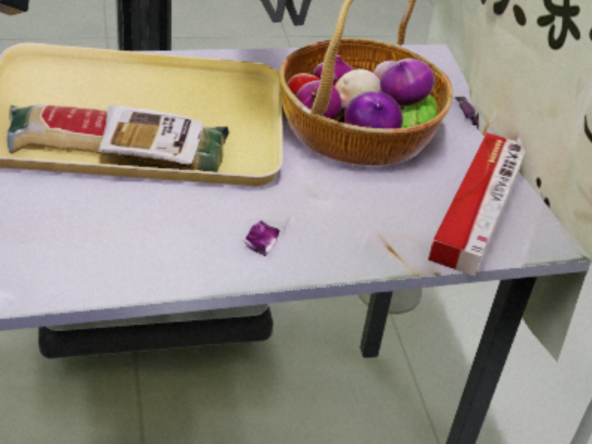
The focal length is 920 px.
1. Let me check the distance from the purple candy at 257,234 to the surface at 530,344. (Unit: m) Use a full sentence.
The actual distance between the purple candy at 257,234 and the surface at 530,344 is close to 1.15 m.
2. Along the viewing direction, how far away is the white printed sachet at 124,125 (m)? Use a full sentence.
From where the picture was taken, the white printed sachet at 124,125 is about 1.30 m away.
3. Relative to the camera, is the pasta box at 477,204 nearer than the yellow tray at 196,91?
yes
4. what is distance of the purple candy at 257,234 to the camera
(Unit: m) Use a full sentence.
As far as I can tell, the purple candy at 257,234 is 1.19 m from the camera.
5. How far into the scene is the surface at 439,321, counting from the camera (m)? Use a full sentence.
The range from the camera to the surface at 439,321 is 2.17 m.
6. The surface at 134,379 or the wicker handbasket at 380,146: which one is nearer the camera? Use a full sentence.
Between the wicker handbasket at 380,146 and the surface at 134,379, the nearer to the camera turns out to be the wicker handbasket at 380,146.
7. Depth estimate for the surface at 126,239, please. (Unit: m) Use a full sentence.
The surface at 126,239 has a depth from the camera of 1.18 m.
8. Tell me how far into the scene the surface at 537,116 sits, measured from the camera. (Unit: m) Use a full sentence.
The depth of the surface at 537,116 is 1.33 m.
